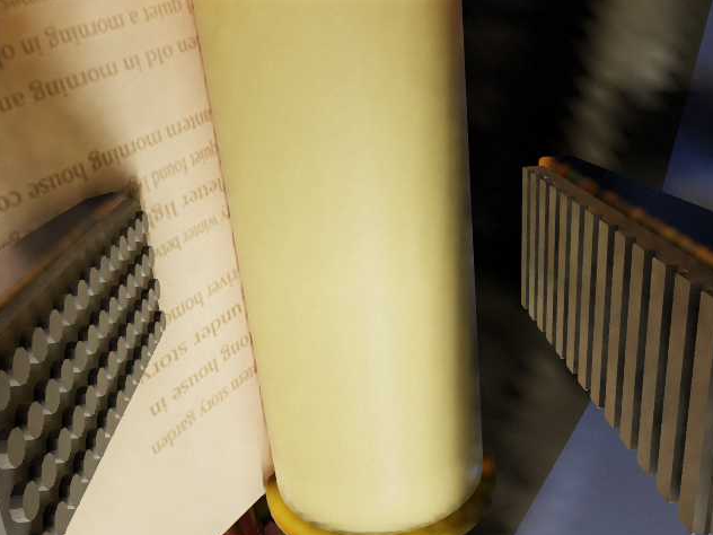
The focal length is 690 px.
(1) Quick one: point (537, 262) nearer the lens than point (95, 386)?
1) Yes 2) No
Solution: 2)
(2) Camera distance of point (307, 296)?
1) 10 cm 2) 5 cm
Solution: 1)
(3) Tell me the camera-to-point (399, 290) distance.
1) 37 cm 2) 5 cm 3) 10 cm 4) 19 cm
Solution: 3)
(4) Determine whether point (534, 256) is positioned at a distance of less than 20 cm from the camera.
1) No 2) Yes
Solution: 2)
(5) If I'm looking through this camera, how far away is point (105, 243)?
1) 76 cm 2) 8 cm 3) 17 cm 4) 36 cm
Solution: 2)
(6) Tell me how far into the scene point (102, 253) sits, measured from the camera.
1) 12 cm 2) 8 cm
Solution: 2)
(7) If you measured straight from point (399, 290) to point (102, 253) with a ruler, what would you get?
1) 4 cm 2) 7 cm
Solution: 1)
